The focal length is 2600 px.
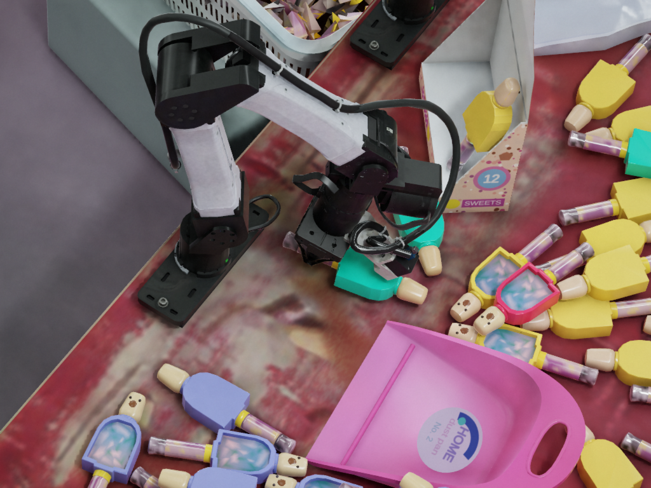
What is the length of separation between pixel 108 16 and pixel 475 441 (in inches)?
44.04

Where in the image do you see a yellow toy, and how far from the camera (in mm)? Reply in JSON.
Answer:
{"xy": [615, 270], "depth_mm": 3235}

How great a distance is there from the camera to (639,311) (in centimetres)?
324.5

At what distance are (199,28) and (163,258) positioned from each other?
431 mm

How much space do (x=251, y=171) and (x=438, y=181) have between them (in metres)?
0.346

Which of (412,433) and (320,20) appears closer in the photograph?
(412,433)

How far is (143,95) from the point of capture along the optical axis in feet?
13.135

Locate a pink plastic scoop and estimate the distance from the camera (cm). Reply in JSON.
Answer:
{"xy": [384, 422], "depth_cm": 315.3}

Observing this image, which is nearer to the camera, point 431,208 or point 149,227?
point 431,208

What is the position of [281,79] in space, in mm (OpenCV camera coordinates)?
(-49, -185, 2917)

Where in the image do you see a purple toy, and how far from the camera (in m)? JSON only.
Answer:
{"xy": [239, 445], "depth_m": 3.101}

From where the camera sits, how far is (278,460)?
10.136 ft

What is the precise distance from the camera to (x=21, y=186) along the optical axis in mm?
4063

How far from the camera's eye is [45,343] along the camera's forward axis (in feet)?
12.834

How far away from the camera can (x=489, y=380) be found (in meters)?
3.178

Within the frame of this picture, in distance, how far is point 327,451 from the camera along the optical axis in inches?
123.07

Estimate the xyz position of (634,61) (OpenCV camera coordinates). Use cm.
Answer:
(41.1, -24.2, 345.7)

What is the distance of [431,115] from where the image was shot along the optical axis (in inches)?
132.54

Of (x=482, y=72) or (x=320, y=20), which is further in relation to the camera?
(x=320, y=20)

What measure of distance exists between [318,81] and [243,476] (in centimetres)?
62.7
